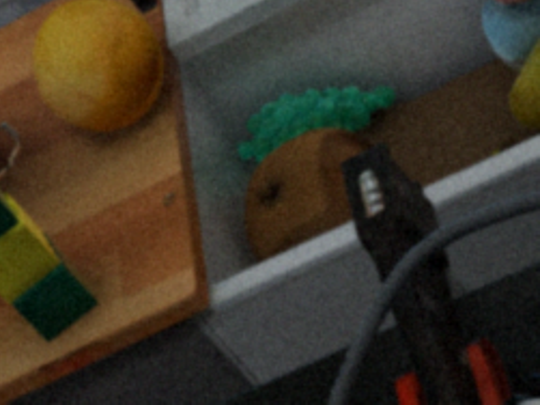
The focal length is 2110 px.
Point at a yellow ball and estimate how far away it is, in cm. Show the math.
Location: (119, 57)
Endpoints: (32, 64), (163, 64)
Span in pixels = 163 - 32 = 131 px
Physical span ~ 6.2 cm
Distance = focal length * physical span / span in pixels = 2110 * 6.2 / 131 = 99.9 cm
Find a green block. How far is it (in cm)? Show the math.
Location: (63, 309)
Endpoints: (22, 316), (74, 265)
Span in pixels = sqrt((74 - 22)**2 + (316 - 265)**2) = 73 px
Physical span ~ 3.4 cm
Distance = focal length * physical span / span in pixels = 2110 * 3.4 / 73 = 98.3 cm
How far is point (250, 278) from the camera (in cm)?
91.9
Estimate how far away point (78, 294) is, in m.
0.937
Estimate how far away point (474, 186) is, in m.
0.877
